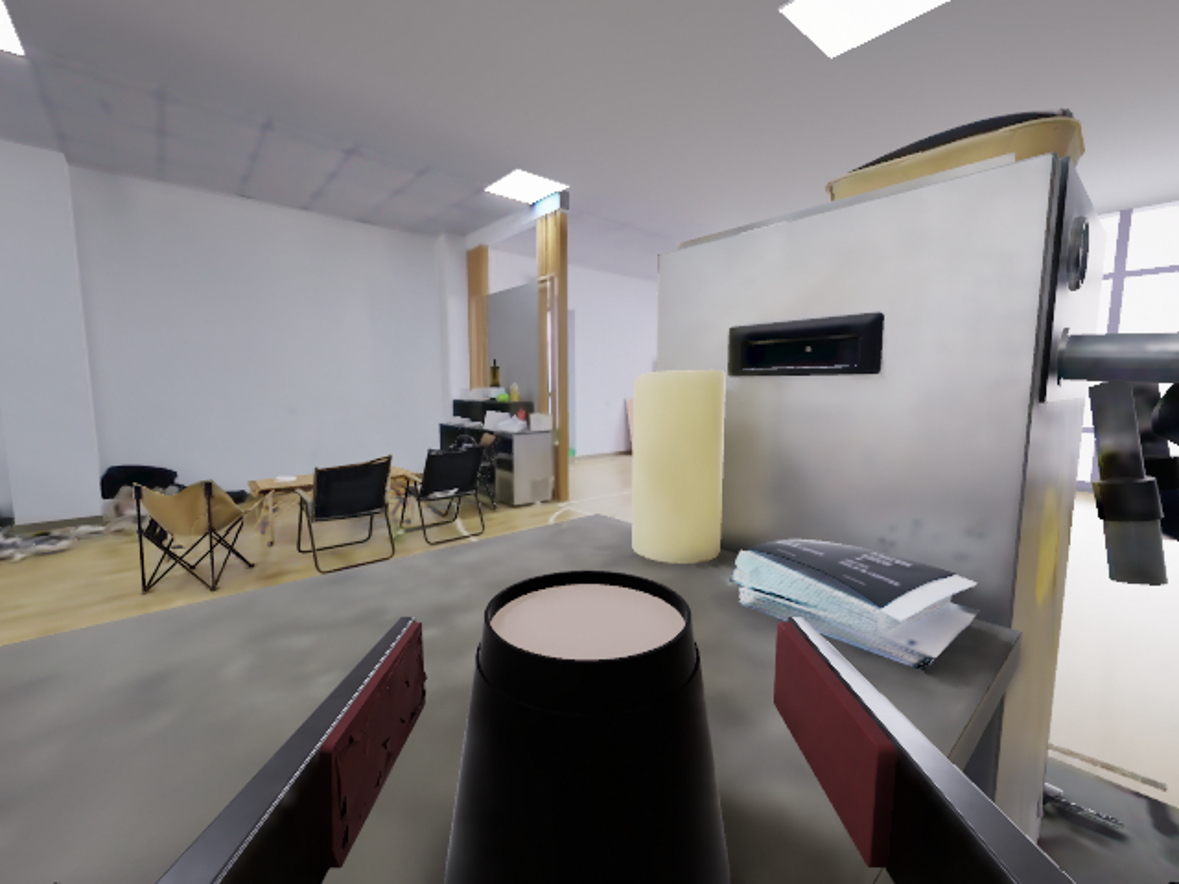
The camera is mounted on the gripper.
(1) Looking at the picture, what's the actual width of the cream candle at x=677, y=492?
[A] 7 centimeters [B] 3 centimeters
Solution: A
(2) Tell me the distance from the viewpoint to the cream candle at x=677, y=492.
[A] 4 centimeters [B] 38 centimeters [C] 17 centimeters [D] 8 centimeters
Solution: B
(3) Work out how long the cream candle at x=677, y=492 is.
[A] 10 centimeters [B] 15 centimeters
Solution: B
